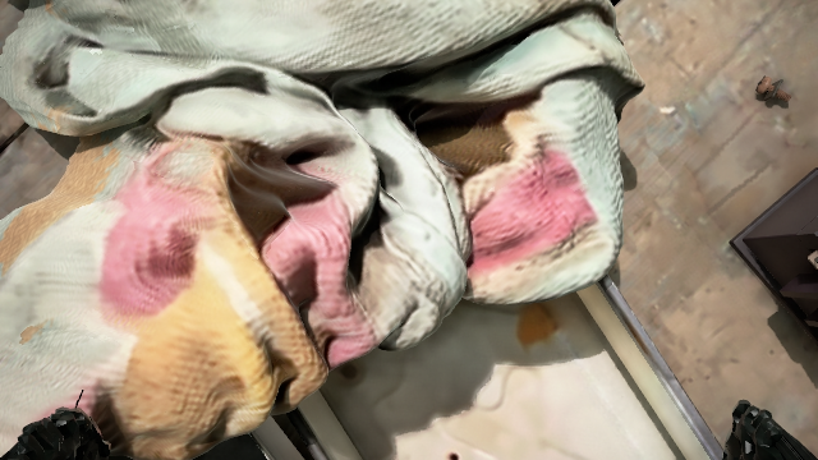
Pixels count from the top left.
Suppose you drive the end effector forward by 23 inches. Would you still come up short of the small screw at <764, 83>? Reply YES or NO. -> NO
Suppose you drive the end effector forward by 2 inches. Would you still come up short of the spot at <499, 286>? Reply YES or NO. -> YES
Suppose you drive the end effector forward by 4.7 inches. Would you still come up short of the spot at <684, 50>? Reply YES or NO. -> YES
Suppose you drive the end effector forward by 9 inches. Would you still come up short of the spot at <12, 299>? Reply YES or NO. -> NO
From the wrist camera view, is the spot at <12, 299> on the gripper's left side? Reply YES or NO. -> YES
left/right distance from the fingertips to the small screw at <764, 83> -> 6.6 inches to the right
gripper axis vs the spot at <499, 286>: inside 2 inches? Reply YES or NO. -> NO
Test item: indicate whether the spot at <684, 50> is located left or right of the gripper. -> Right
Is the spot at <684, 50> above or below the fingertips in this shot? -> Above
